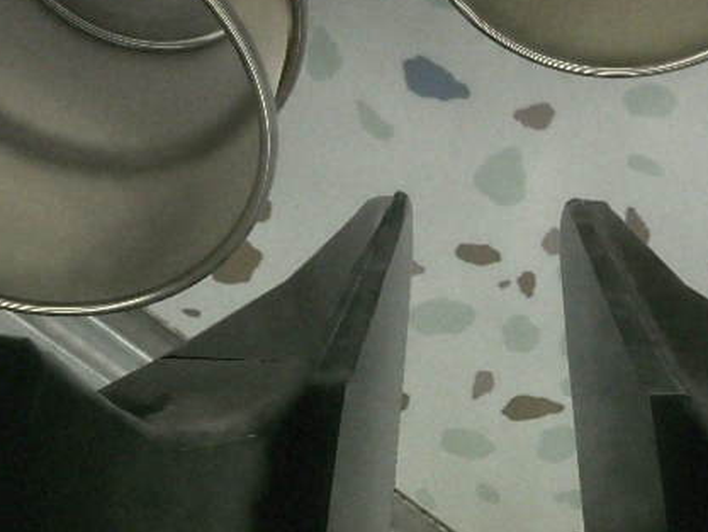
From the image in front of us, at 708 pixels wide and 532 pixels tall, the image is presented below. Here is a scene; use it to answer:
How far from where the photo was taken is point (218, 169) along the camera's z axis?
21.6 centimetres

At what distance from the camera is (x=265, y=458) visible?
0.241 ft

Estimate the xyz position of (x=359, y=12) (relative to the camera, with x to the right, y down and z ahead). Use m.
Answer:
(0.001, -0.066, 0.297)

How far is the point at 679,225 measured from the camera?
330 millimetres

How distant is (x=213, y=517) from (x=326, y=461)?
23 mm

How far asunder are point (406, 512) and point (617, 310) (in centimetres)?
36.2

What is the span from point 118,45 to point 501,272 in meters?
0.141

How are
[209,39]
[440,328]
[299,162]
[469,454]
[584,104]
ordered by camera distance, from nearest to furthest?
[209,39], [584,104], [299,162], [440,328], [469,454]

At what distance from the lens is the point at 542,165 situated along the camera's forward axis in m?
0.321

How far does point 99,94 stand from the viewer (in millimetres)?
246

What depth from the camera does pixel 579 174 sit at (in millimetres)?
322

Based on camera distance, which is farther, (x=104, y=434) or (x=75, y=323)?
(x=75, y=323)

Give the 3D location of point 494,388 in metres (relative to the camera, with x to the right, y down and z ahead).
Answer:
(0.047, 0.041, 0.378)

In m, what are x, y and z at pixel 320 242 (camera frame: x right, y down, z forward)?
(-0.010, -0.007, 0.346)

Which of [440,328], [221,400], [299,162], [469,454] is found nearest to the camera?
[221,400]

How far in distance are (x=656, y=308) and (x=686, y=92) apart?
21.7 cm

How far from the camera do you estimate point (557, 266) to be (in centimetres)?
34.4

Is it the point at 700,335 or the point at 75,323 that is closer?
the point at 700,335

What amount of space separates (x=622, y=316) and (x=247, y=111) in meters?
0.134

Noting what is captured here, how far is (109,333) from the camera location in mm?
375

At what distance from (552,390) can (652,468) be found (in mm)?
301

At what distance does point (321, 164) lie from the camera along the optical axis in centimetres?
32.8

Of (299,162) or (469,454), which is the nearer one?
(299,162)
